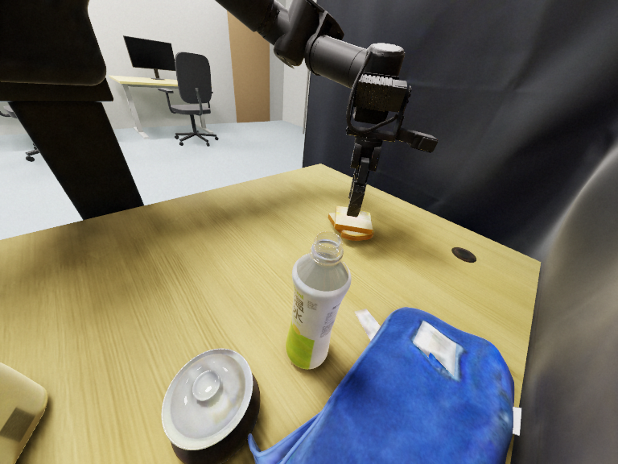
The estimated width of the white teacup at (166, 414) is 8.7 cm.
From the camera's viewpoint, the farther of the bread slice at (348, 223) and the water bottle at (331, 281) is the bread slice.
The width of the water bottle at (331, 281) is 5.3 cm.
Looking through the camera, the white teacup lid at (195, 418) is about 20.3 cm away.
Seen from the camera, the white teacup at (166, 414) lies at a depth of 21.0 cm.
